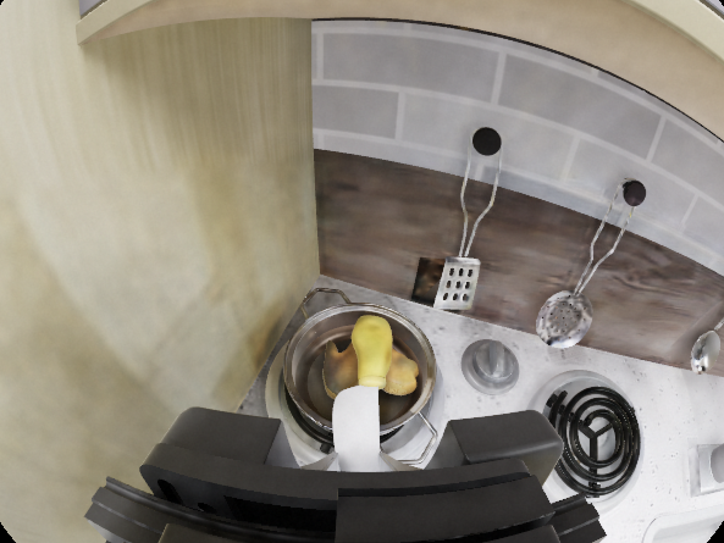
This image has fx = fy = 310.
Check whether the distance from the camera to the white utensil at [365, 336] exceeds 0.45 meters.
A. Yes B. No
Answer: B
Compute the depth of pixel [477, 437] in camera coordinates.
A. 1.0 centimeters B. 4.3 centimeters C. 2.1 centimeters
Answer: B
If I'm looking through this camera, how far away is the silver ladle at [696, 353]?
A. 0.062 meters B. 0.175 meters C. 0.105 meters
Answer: B
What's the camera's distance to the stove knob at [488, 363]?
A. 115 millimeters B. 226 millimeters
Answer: B
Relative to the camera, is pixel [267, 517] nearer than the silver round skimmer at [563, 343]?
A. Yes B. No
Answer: A
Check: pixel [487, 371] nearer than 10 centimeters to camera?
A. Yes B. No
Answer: B
